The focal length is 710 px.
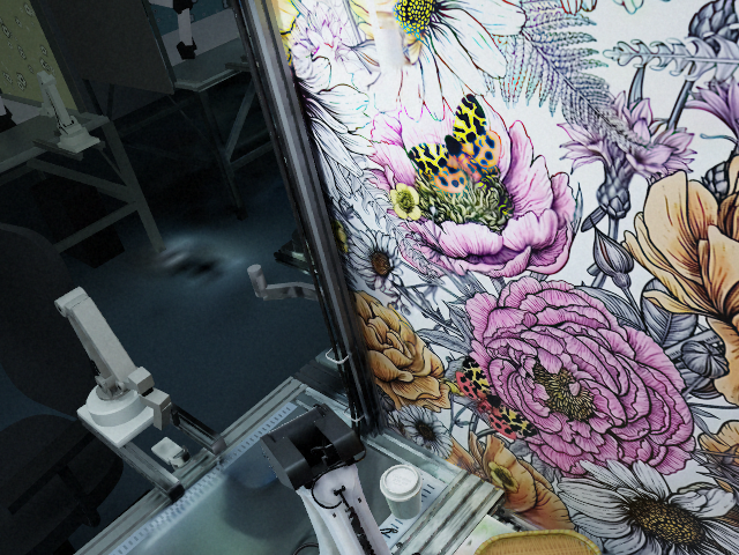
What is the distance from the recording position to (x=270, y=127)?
103.0cm

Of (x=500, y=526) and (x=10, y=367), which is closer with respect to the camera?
(x=500, y=526)

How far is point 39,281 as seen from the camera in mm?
1738

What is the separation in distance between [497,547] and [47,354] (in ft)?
4.326

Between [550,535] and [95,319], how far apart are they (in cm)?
89.9

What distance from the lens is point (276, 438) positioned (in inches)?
33.49

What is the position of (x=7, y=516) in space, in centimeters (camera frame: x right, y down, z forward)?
(-92.6, 61.0, 182.1)

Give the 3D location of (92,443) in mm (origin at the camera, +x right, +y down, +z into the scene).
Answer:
(-772, 462, 1986)

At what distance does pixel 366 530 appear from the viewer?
0.792m

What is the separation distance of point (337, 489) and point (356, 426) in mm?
573

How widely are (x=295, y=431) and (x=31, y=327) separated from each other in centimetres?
128.8

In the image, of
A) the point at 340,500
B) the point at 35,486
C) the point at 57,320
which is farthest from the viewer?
the point at 57,320

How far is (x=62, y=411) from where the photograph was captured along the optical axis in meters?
1.983

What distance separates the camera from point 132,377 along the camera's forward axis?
132.5cm

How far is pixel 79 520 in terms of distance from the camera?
1.814m

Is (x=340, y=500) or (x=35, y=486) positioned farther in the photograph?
(x=35, y=486)

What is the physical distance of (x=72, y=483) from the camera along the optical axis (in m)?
1.700

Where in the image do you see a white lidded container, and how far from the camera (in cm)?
(407, 509), 118.9 cm
